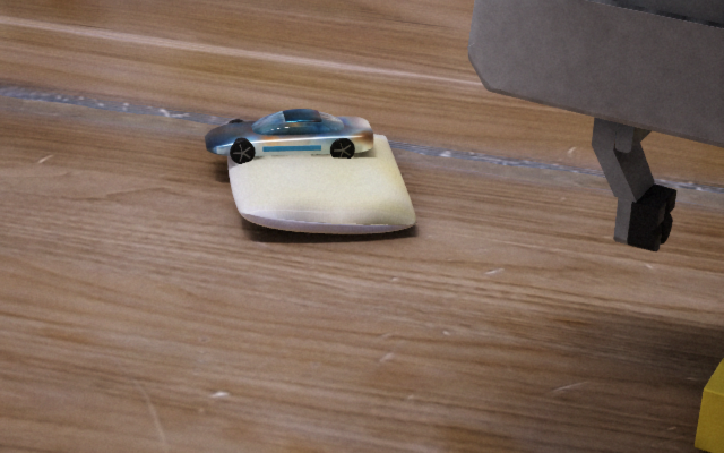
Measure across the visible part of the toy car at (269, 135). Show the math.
True size ~ 7.7 cm
Endpoints: (204, 139), (372, 130)
Apparent size = sqrt((372 - 204)**2 + (139 - 130)**2) = 168 px
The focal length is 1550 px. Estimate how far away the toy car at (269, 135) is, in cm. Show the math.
Depth = focal length * true size / apparent size = 1550 * 7.7 / 168 = 71.0 cm
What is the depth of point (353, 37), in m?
0.886
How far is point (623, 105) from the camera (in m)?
0.488
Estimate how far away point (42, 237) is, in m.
0.658
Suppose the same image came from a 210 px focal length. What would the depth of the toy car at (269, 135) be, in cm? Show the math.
Depth = focal length * true size / apparent size = 210 * 7.7 / 168 = 9.6 cm
